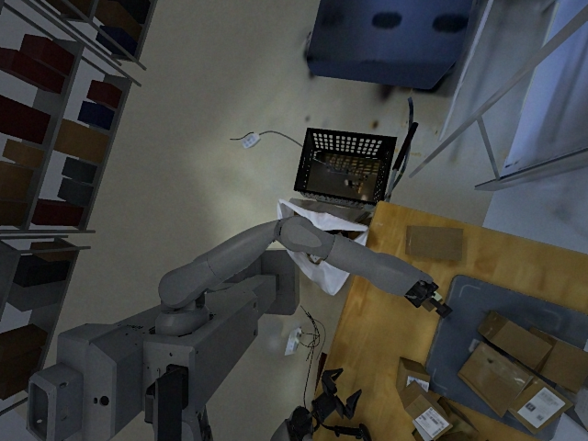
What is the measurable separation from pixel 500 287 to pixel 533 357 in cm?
23.5

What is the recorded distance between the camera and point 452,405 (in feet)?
2.605

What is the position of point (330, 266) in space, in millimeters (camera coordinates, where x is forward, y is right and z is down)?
(1134, 215, 275)

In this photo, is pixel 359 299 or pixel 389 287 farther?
pixel 359 299

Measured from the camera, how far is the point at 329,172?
1.330 m

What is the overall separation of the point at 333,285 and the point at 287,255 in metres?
0.504

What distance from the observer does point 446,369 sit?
0.797 metres

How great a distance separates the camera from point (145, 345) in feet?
1.730

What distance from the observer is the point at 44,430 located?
44.5 cm

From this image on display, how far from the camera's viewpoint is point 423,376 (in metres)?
0.758

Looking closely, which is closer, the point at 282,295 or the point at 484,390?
the point at 484,390

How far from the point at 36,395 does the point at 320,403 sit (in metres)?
0.758

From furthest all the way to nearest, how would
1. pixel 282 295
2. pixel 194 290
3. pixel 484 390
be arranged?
1. pixel 282 295
2. pixel 484 390
3. pixel 194 290

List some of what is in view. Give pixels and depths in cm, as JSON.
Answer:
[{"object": "black plastic crate", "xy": [356, 186], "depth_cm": 128.7}, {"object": "large taped brown parcel", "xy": [500, 371], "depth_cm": 67.2}]

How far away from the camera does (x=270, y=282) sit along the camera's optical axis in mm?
1258

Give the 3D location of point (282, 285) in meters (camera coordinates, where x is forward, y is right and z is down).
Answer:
(1.494, -0.090, 0.506)

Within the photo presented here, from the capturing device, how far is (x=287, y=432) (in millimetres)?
616

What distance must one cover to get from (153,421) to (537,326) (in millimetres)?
1290
